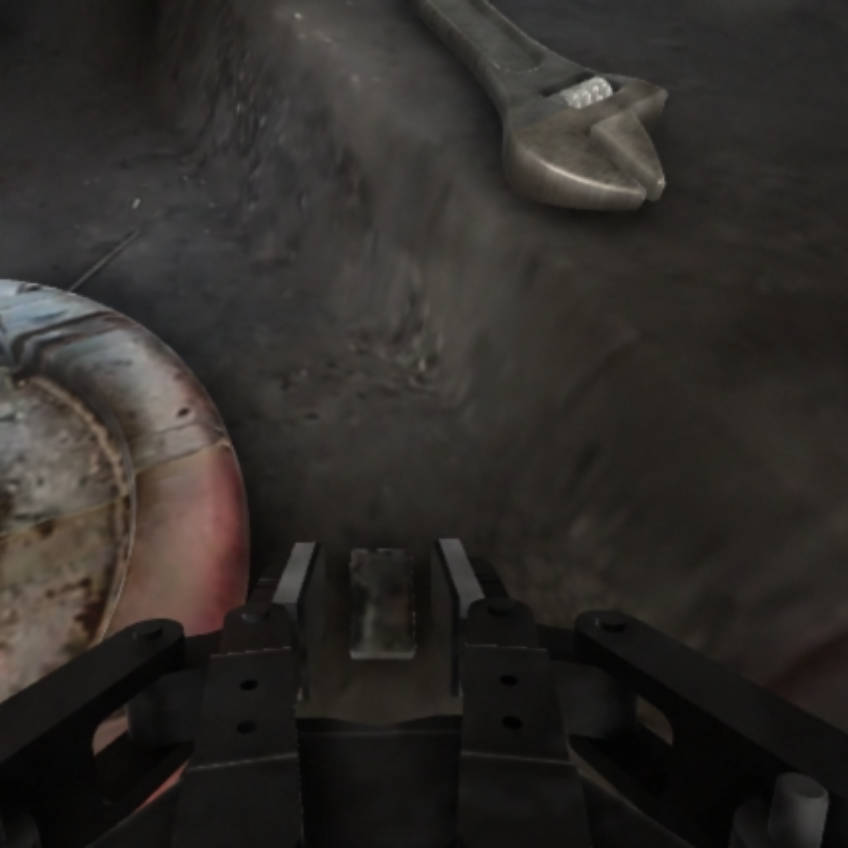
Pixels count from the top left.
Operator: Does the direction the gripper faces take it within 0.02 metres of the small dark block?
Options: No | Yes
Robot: Yes
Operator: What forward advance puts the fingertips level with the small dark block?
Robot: 0.010 metres
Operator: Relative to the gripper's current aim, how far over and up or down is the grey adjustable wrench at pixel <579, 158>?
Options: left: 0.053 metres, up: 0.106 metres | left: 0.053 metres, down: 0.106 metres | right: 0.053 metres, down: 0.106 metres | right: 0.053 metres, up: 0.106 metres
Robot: right: 0.053 metres, up: 0.106 metres
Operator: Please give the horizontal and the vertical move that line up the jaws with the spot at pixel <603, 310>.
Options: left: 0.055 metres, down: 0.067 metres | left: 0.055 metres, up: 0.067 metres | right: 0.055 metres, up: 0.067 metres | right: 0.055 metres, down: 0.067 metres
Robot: right: 0.055 metres, up: 0.067 metres
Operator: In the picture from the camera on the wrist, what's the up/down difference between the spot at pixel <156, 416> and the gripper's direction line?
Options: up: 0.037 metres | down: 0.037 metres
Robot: up: 0.037 metres
